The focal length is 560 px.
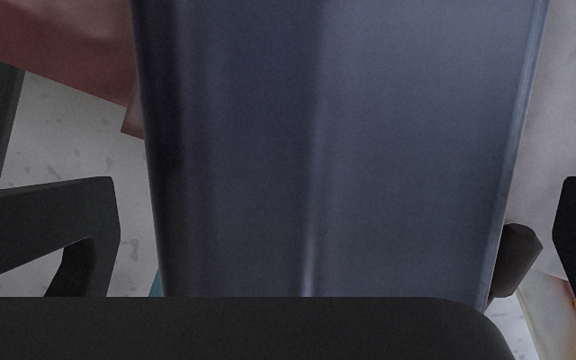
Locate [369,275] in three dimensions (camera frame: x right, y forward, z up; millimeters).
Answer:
(18, 123, -21)

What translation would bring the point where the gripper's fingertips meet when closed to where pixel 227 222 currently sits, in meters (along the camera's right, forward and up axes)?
(-0.023, 0.007, -0.004)

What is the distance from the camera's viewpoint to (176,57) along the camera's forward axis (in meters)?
0.106

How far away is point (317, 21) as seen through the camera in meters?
0.101

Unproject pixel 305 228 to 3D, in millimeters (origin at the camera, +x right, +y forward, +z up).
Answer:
(4, 120, -10)

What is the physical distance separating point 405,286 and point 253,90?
0.179ft

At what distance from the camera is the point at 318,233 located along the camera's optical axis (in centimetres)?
12.0

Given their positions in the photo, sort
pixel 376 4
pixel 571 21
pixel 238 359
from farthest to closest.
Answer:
pixel 571 21, pixel 376 4, pixel 238 359

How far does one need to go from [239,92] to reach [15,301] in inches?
3.14

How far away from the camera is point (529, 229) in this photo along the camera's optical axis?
5.38 inches

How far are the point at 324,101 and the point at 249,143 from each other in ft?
0.057

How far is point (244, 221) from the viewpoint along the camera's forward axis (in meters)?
0.120

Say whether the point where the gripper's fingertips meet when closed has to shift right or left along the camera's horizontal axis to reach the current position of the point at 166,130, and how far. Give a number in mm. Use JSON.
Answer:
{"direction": "left", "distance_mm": 34}

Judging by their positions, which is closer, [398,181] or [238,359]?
[238,359]

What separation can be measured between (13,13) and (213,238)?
0.260 ft

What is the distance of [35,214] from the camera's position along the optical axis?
7.9 cm

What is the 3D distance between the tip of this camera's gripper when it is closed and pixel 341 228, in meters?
0.007

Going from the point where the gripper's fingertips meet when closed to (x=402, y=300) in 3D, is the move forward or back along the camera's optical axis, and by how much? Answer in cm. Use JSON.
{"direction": "back", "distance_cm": 8.2}

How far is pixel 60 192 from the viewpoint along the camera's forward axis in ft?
0.284

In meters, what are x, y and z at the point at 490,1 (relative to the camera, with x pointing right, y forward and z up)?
(0.035, 0.097, 0.031)

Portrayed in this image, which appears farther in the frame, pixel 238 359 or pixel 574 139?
pixel 574 139

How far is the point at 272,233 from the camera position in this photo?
0.397ft

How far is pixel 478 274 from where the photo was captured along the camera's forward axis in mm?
121

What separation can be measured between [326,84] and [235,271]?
48 millimetres

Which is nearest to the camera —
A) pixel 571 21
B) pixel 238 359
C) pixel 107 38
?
pixel 238 359

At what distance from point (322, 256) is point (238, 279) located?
0.020 m
